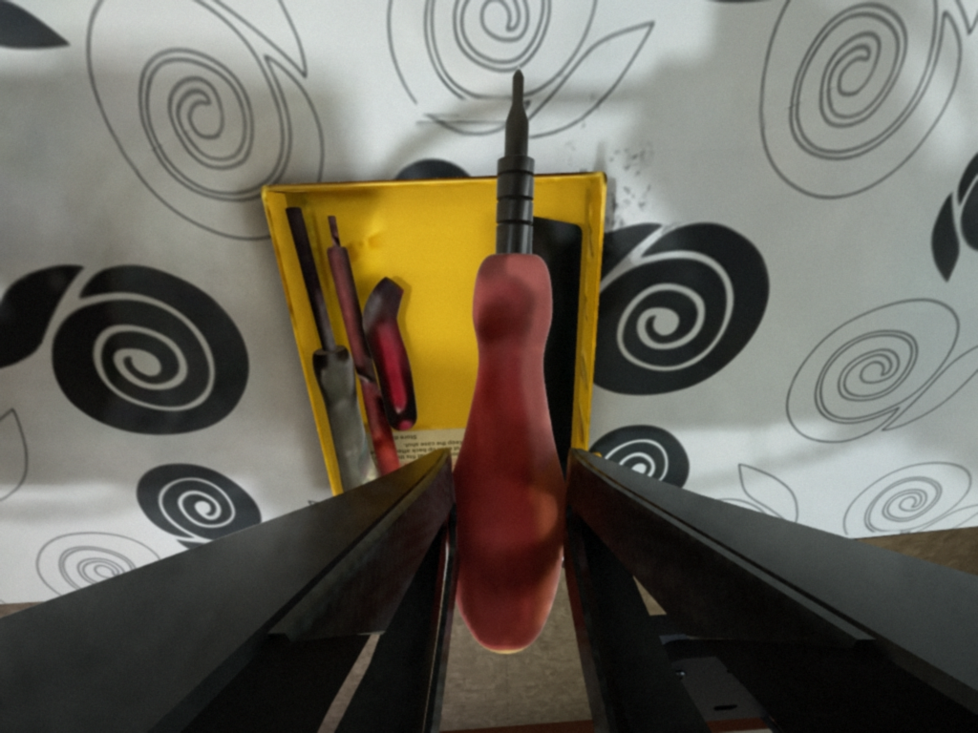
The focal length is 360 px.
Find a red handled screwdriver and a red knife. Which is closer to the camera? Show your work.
Red handled screwdriver: at (499, 443), depth ≈ 6.7 cm
Red knife: at (384, 296), depth ≈ 12.4 cm
Compare the depths: 6.7 < 12.4
Closer to the camera: red handled screwdriver
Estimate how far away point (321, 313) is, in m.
0.12
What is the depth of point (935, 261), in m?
0.14
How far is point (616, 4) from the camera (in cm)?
10.5
